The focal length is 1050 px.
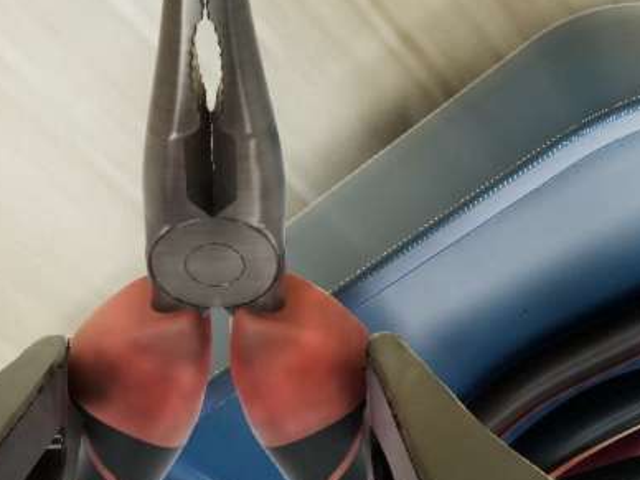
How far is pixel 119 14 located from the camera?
0.23 meters

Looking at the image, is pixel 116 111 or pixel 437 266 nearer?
pixel 116 111

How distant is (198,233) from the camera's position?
4.80 inches

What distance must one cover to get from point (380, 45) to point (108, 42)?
0.206ft

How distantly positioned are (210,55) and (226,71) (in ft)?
0.45

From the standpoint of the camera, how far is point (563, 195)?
26.5 cm

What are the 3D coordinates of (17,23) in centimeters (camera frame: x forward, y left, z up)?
(23.5, 6.9, 4.9)

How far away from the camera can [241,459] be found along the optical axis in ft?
1.08

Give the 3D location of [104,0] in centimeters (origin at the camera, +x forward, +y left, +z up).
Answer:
(23.2, 4.8, 5.4)

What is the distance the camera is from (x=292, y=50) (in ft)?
0.79

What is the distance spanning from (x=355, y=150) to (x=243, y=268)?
137 mm

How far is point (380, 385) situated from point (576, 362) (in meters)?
0.17

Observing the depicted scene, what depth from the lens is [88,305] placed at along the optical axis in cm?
29.1

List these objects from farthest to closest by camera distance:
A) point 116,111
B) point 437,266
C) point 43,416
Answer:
point 437,266 → point 116,111 → point 43,416

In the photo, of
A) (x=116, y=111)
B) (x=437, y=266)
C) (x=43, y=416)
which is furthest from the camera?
(x=437, y=266)

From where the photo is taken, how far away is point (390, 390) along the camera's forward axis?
12.6 centimetres

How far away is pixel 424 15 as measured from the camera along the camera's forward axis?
0.24 meters

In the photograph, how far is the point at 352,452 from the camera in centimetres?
15.0

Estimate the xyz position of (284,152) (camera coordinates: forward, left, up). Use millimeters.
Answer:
(259, 9, 22)

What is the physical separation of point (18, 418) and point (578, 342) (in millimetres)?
196

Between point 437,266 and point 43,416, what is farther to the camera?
point 437,266

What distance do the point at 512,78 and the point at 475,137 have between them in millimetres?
17
